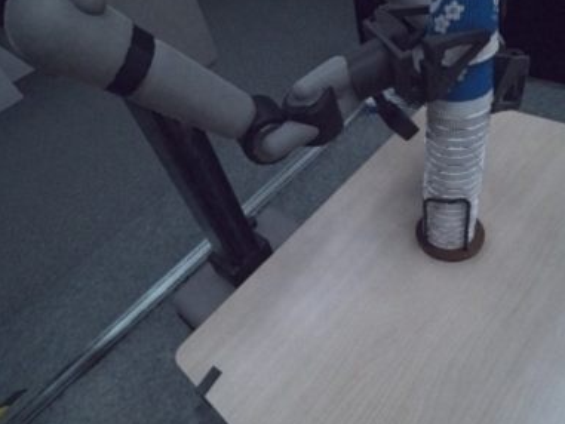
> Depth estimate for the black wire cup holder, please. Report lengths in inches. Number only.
26.9
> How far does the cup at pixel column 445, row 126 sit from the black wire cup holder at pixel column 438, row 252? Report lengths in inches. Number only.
9.6
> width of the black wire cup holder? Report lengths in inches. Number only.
4.3
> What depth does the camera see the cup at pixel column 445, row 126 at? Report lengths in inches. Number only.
20.6
